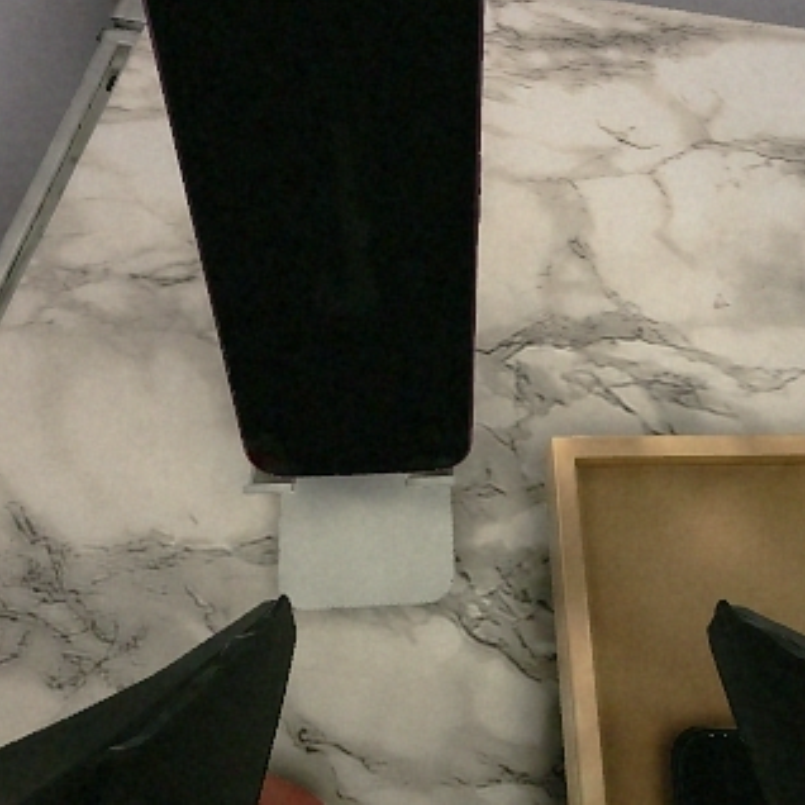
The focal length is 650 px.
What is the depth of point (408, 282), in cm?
17.1
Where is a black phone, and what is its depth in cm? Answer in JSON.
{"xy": [269, 46], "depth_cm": 13.8}
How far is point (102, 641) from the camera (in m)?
0.243
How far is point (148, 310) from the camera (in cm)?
29.2
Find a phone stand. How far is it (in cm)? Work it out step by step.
Location: (345, 548)
Edge pixels: (279, 537), (452, 537)
Size in the image = 452 - 279 = 173 px
Physical size ≈ 6.7 cm
Depth = focal length · physical size / size in the image = 650 · 6.7 / 173 = 25.2 cm
